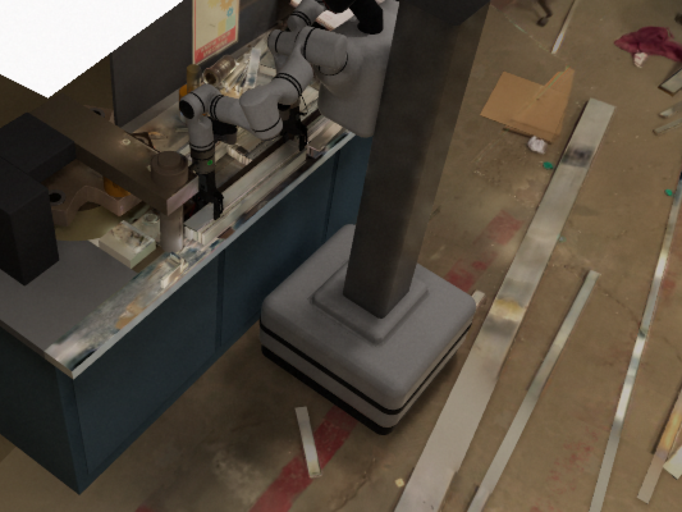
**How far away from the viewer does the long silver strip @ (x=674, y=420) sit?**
About 10.1 ft

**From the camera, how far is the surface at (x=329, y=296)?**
About 9.3 ft

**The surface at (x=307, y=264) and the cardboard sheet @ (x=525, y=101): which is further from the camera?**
The cardboard sheet @ (x=525, y=101)

